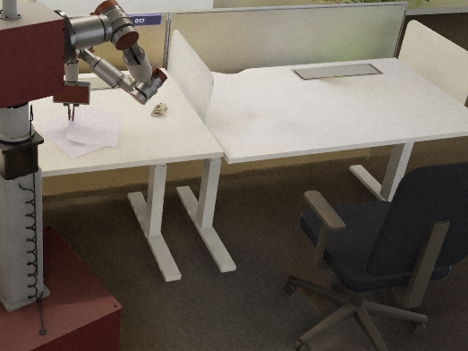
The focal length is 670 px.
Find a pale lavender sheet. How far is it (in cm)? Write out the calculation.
Position in the image: (95, 123)
Endpoints: (68, 122), (118, 130)
Size in pixels = √((118 - 68)² + (130 - 122)²) = 51 px
Real size ≈ 21.2 cm
Depth = focal length × real size / size in pixels = 670 × 21.2 / 51 = 278.5 cm
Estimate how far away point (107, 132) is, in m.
2.789
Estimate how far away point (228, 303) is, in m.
3.009
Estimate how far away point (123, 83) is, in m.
2.597
